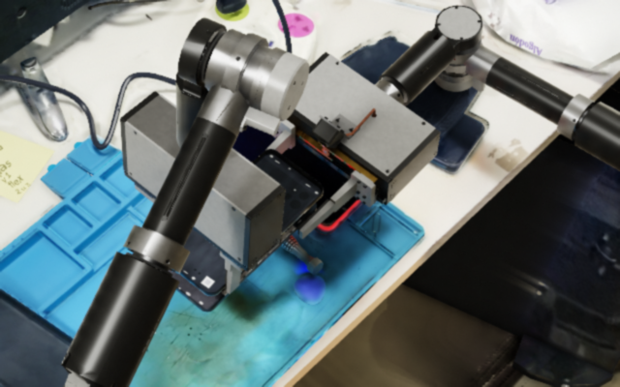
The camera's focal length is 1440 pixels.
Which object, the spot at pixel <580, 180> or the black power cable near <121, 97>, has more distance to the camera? the spot at pixel <580, 180>
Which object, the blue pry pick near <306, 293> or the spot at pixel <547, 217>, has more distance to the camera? the spot at pixel <547, 217>
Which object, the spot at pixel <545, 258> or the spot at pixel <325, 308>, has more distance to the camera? the spot at pixel <545, 258>
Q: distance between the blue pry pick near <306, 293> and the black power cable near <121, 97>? roughly 0.31 m
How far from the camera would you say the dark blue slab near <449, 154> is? roughly 1.59 m
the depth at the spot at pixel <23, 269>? roughly 1.48 m
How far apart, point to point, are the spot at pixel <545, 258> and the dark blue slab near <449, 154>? roughly 0.67 m
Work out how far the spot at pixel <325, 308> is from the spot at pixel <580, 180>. roughly 0.68 m
